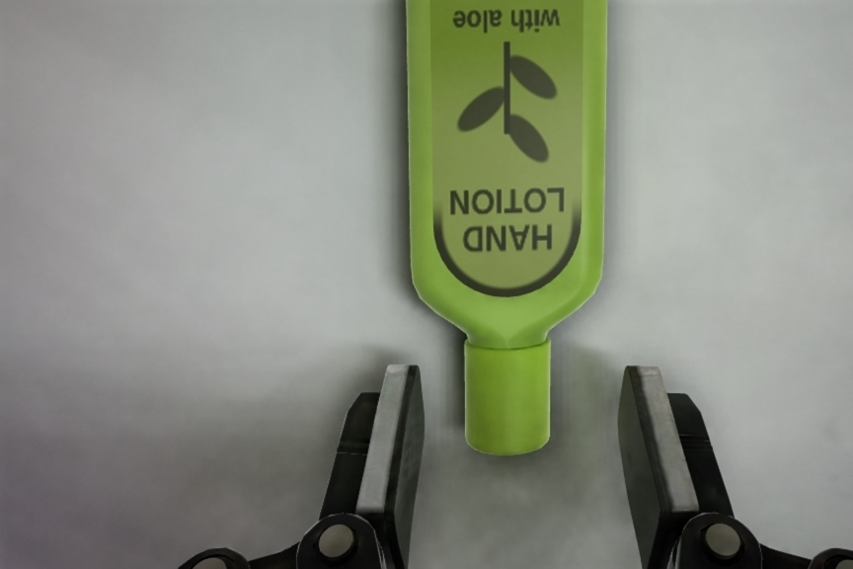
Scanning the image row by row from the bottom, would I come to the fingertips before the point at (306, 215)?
Yes.
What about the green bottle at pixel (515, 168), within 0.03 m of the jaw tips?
no
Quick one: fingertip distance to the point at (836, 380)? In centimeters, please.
Approximately 8.1 cm.
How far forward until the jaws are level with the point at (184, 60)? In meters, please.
0.047 m along the approach axis.
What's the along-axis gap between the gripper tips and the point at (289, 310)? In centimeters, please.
About 1.9 cm.
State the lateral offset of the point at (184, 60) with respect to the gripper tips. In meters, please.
Around 0.077 m to the left.
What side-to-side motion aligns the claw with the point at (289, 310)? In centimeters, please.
5.6 cm to the left, approximately.
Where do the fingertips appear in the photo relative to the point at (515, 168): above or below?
In the photo, the fingertips are below the point at (515, 168).
